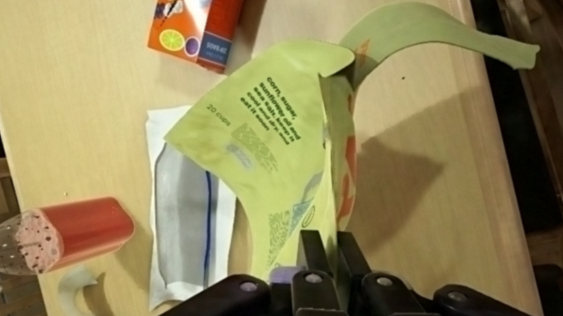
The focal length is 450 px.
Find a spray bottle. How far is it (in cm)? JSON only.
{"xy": [54, 233], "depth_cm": 54.8}
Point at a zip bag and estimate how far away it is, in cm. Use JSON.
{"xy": [192, 190], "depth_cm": 59.2}
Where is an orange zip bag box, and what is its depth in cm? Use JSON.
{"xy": [208, 45], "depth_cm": 50.7}
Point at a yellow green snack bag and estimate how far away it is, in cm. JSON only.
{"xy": [298, 119], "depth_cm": 32.9}
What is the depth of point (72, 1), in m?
0.657
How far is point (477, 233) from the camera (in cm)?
44.1
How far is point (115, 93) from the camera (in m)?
0.642
